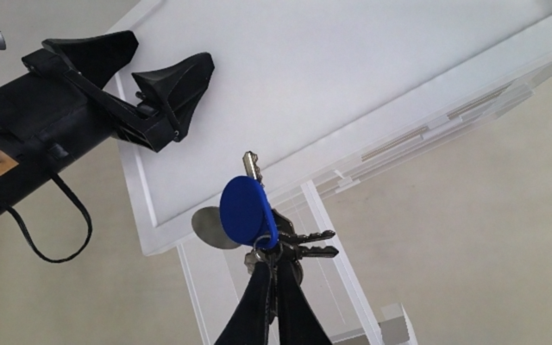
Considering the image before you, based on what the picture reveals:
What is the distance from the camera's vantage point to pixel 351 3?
184mm

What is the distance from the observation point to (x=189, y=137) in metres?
0.22

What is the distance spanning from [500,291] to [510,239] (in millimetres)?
64

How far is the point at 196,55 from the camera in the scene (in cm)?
20.6

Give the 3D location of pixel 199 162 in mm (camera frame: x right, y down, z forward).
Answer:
(-65, -8, 216)

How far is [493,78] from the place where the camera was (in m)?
0.14

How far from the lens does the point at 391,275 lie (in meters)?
0.36

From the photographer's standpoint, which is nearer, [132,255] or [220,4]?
[220,4]

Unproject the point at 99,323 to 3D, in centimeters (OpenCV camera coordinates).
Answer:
(-37.9, 32.4, 54.8)

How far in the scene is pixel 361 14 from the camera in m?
0.18

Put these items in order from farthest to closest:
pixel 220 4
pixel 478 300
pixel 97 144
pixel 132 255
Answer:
pixel 132 255 > pixel 478 300 > pixel 220 4 > pixel 97 144

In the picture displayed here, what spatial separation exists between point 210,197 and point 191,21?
0.17 m

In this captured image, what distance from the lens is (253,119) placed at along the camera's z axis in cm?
20.2

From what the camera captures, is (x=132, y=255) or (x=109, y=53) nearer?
(x=109, y=53)

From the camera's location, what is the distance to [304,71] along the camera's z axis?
191 millimetres

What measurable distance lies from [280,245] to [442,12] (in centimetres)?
17.5

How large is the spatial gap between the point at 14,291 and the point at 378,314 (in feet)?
2.96
